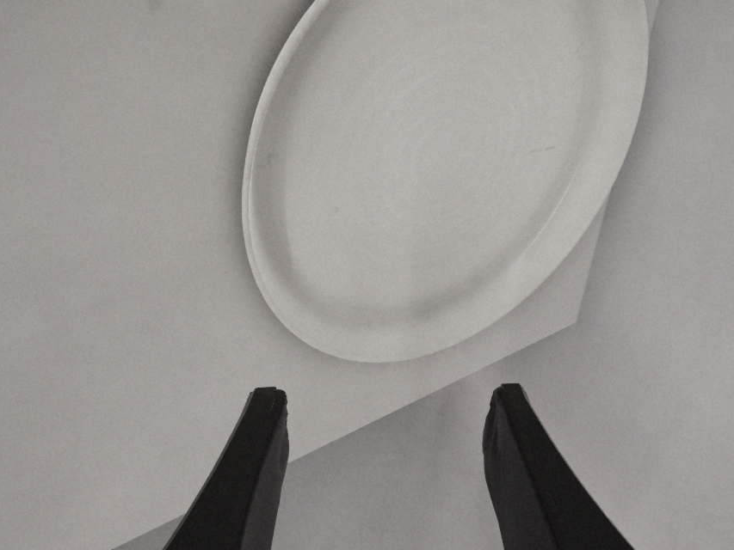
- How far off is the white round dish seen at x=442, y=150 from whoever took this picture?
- 230 millimeters
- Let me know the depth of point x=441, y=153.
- 230 millimeters
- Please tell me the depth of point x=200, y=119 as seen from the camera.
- 178 millimeters
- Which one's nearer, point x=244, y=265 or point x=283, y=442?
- Point x=283, y=442
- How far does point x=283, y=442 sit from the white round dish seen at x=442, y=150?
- 153 millimeters
